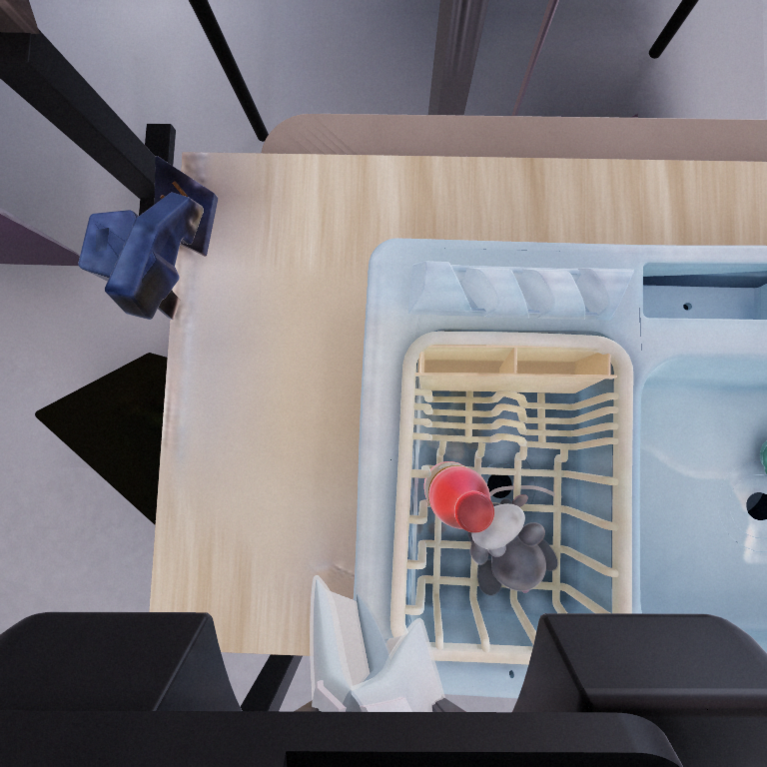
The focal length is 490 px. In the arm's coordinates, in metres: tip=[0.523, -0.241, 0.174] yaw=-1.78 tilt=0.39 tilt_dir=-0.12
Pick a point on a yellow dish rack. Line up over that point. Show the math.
Yellow dish rack: pixel (512, 365)
Spot straight below the gripper: (391, 563)
Offset right in the picture ≈ 0.072 m
Offset up in the picture ≈ 0.115 m
Picture right, in the arm's axes = (cos(yaw), sin(yaw)) = (cos(-1.78), sin(-1.78)) = (-0.208, -0.978)
Picture up, in the arm's axes = (-sin(yaw), cos(yaw)) = (0.978, -0.208)
Move = offset right × picture right + offset up × picture up = 0.072 × (-0.208, -0.978) + 0.115 × (0.978, -0.208) = (0.097, -0.094) m
Goal = tip + move = (0.523, -0.241) + (0.097, -0.094) = (0.620, -0.335) m
Length of the move = √(0.097² + (-0.094)²) = 0.135 m
Lined up already (within 0.02 m)? 0.135 ≥ 0.02, so no
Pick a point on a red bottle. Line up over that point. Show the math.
Red bottle: pixel (451, 479)
Spot straight below the gripper: (391, 563)
Offset right in the picture ≈ 0.033 m
Offset up in the picture ≈ 0.052 m
Picture right, in the arm's axes = (cos(yaw), sin(yaw)) = (cos(-1.78), sin(-1.78)) = (-0.208, -0.978)
Picture up, in the arm's axes = (-sin(yaw), cos(yaw)) = (0.978, -0.208)
Move = offset right × picture right + offset up × picture up = 0.033 × (-0.208, -0.978) + 0.052 × (0.978, -0.208) = (0.044, -0.043) m
Goal = tip + move = (0.523, -0.241) + (0.044, -0.043) = (0.567, -0.284) m
Length of the move = √(0.044² + (-0.043)²) = 0.062 m
Lined up already (within 0.02 m)? 0.062 ≥ 0.02, so no
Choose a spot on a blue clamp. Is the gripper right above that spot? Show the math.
Blue clamp: pixel (180, 202)
Spot straight below the gripper: (391, 563)
Offset right in the picture ≈ -0.147 m
Offset up in the picture ≈ 0.237 m
Picture right, in the arm's axes = (cos(yaw), sin(yaw)) = (cos(-1.78), sin(-1.78)) = (-0.208, -0.978)
Picture up, in the arm's axes = (-sin(yaw), cos(yaw)) = (0.978, -0.208)
Move = offset right × picture right + offset up × picture up = -0.147 × (-0.208, -0.978) + 0.237 × (0.978, -0.208) = (0.262, 0.094) m
Goal = tip + move = (0.523, -0.241) + (0.262, 0.094) = (0.785, -0.147) m
Length of the move = √(0.262² + 0.094²) = 0.278 m
Lined up (within 0.02 m)? 0.278 ≥ 0.02, so no
